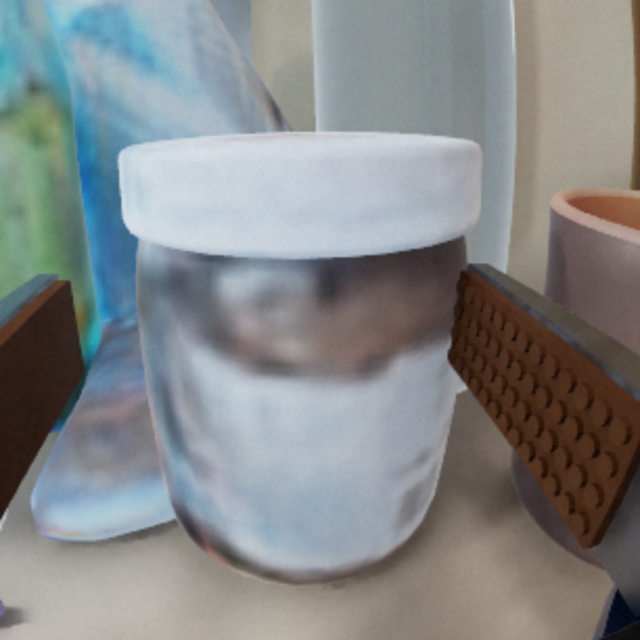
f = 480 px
What's the camera-distance offset of the spot at pixel column 145, row 484 beyond the spot at pixel column 578, row 252, in m? Digits only.
0.023

Is it the case that the spot at pixel column 116, row 84 lies farther from the camera than the spot at pixel column 636, row 256?
Yep

How far from the camera would you say the spot at pixel column 136, row 233 is, in m? Digits only.
0.087

Tell me whether the spot at pixel column 544, row 308 is closer to the camera than the spot at pixel column 392, row 480.
Yep

Say how far the spot at pixel column 636, row 256 is from the spot at pixel column 578, row 252. (in m) Digits only.
0.018

